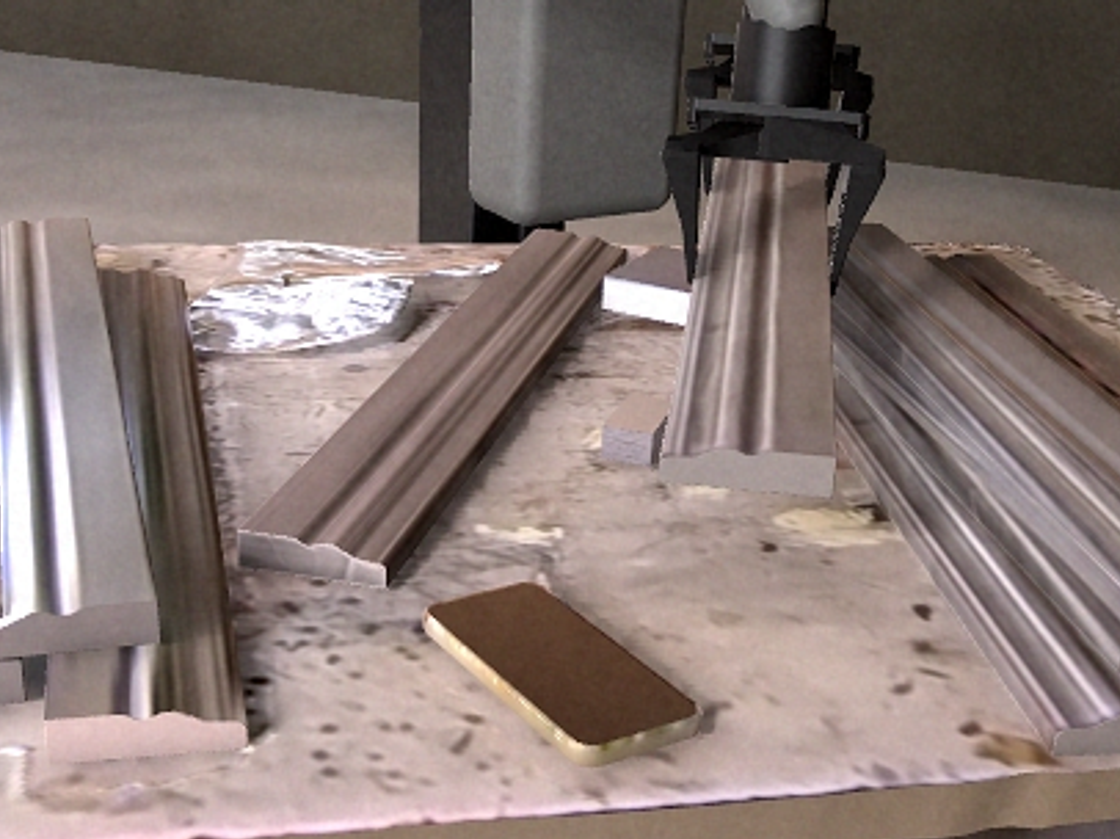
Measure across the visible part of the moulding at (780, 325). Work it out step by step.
Real span ≈ 8.1 cm
Opposite edges: (687, 316), (832, 331)
Span in the image = √((832 - 687)² + (331 - 316)²) = 146 px
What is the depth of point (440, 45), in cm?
148.9
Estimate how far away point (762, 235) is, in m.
1.043
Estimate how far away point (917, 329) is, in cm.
103.6
